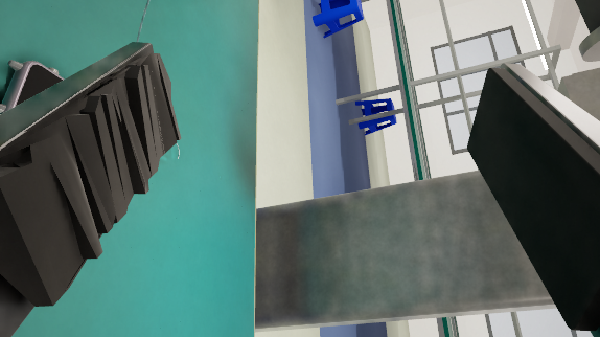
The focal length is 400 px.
1. I need to know which of the surface at (109, 254) and the surface at (407, 273) is closer to the gripper fingertips. Answer in a sentence.
In the comparison of the surface at (109, 254) and the surface at (407, 273), the gripper's nearest is the surface at (109, 254).
2. how much further forward from fingertips to the surface at (246, 61)
Answer in a sentence.
The axial distance from the jaws to the surface at (246, 61) is 384 mm.
3. Figure out whether the surface at (246, 61) lies left or right of the hand. Answer in a sentence.
To grasp the surface at (246, 61), the jaws have to slide left.
